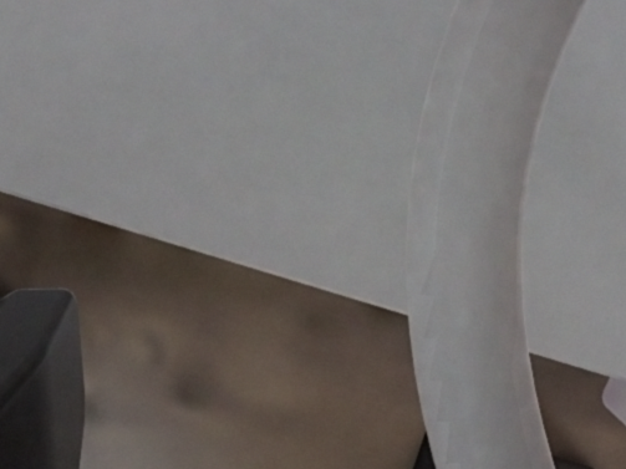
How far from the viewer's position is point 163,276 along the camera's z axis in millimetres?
1131

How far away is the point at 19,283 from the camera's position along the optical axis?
1.114 metres

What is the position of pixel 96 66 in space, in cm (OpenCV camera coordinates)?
(-4.7, -3.7, 33.5)

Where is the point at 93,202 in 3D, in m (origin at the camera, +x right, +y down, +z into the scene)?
(-0.048, -0.007, 0.340)

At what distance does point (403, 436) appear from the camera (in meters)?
1.181

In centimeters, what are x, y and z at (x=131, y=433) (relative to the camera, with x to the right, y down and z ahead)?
(-13.6, 14.9, 114.5)

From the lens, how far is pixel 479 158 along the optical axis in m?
0.137

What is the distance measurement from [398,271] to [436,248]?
0.703 ft

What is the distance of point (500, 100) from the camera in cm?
13.6

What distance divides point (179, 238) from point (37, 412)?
253mm

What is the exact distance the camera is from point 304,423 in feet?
3.826

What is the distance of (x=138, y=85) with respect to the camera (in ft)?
1.106

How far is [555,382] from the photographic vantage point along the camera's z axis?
47.07 inches

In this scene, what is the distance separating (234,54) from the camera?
0.339 meters

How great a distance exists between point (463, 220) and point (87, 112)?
0.209m
